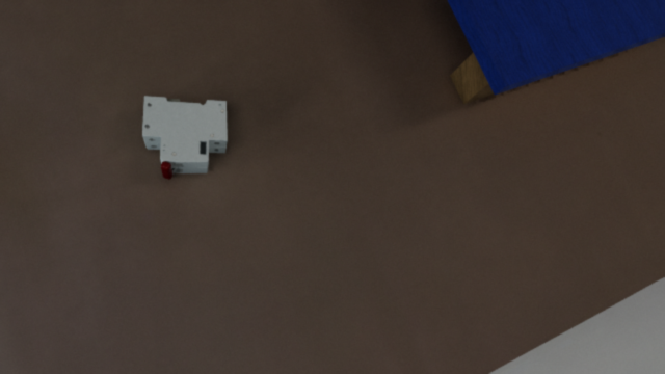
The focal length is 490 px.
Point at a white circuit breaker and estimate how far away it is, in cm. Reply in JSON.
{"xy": [178, 145], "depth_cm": 45.2}
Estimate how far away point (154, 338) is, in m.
0.439
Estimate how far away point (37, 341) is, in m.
0.416
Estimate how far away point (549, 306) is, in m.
0.549
